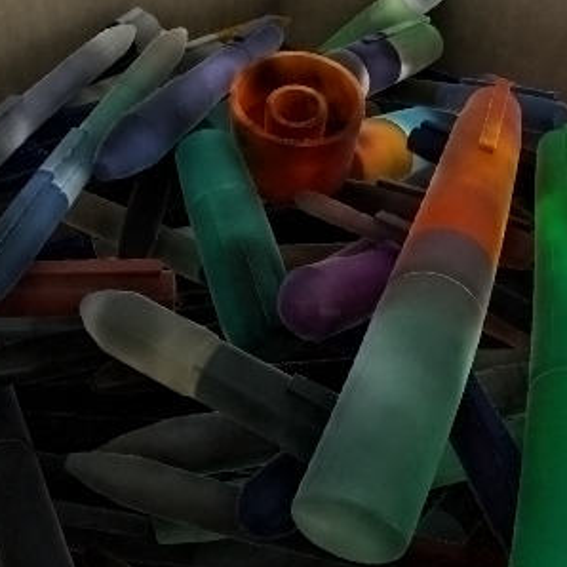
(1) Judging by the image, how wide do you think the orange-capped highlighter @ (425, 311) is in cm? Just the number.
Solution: 1.4
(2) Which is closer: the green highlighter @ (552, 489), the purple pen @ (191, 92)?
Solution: green highlighter
